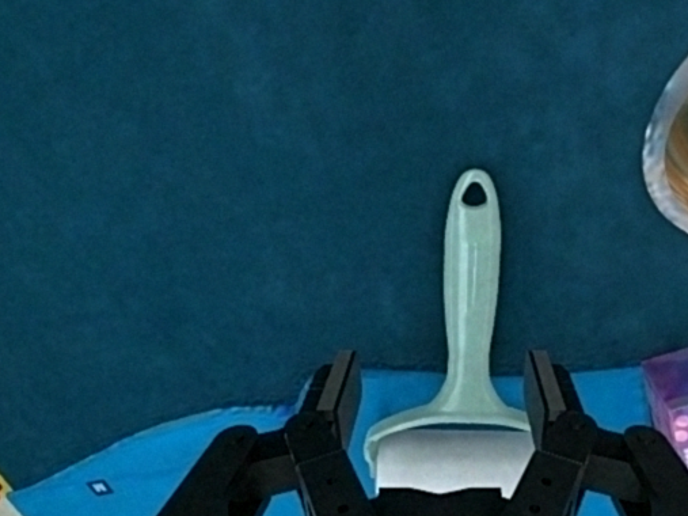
- Q: distance between the lint roller at (419,467) and point (623,370) (cm)? Answer in JSON.
- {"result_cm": 13.1}
- Taking 10 cm as the threshold, is the lint roller at (419,467) beyond it from the camera? Answer in JSON.
- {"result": true}
- I need the actual distance from point (448,280) to point (652,141), not the on-screen one. [cm] Answer in JSON.
- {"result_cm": 11.6}
- Along the viewing direction, how far away is point (683,174) (cm)? Answer in JSON.
- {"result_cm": 20.1}
- Which of these two is further from the camera: point (623,370), point (318,455)? Answer in JSON.
- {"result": "point (623,370)"}
- Tell me whether point (360,465) is closer to the camera than point (652,141). Answer in JSON.
- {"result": false}
- What distance is point (448,280) from the camera at (cm)? Answer in JSON.
- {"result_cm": 24.9}
- What's the as-the-crow-flies distance from point (448,321) to point (683,174) (cm)? Answer in JSON.
- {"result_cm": 12.8}
